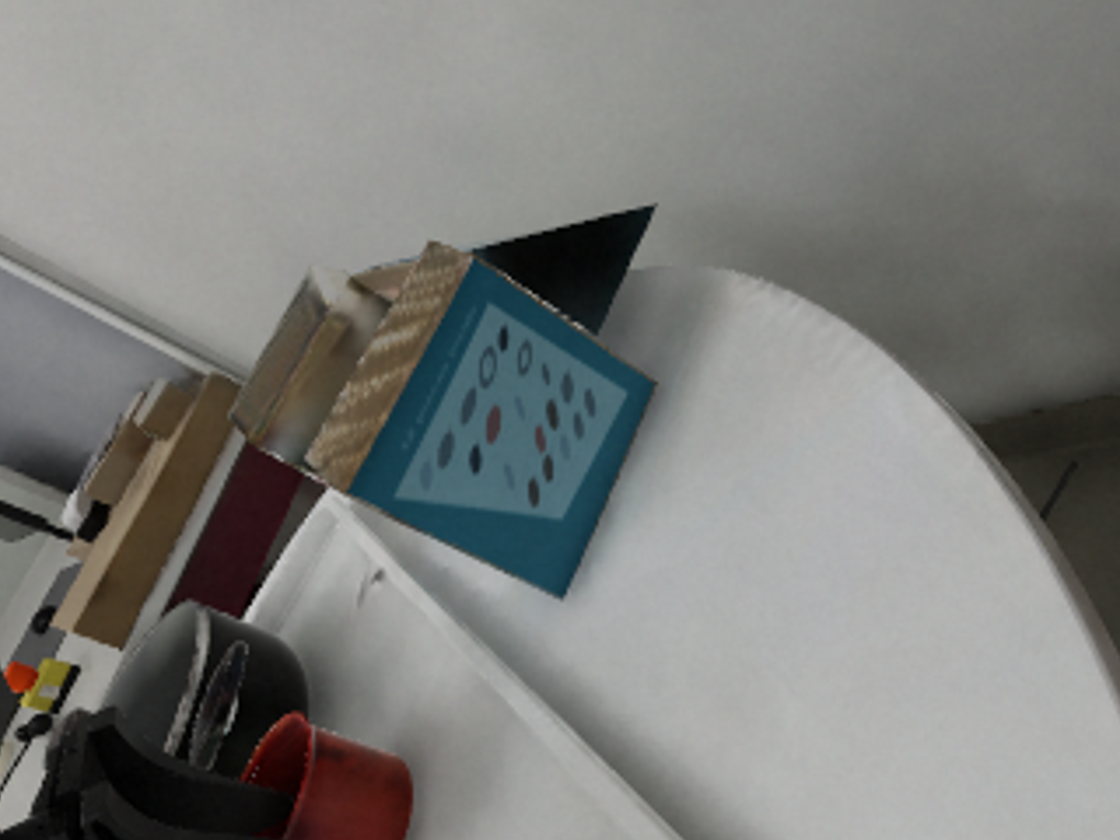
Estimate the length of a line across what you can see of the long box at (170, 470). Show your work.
Actual size ≈ 46.7 cm
Opposite edges: (85, 636), (220, 374)
Apparent size = sqrt((220 - 85)^2 + (636 - 374)^2) = 295 px
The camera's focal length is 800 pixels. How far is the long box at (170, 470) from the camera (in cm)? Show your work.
Depth = focal length * actual size / apparent size = 800 * 46.7 / 295 = 126.6 cm
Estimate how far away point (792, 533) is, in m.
0.394
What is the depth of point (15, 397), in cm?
188.0
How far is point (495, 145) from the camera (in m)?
0.858
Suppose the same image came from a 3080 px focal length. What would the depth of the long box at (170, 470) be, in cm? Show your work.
Depth = focal length * actual size / apparent size = 3080 * 46.7 / 295 = 487.6 cm
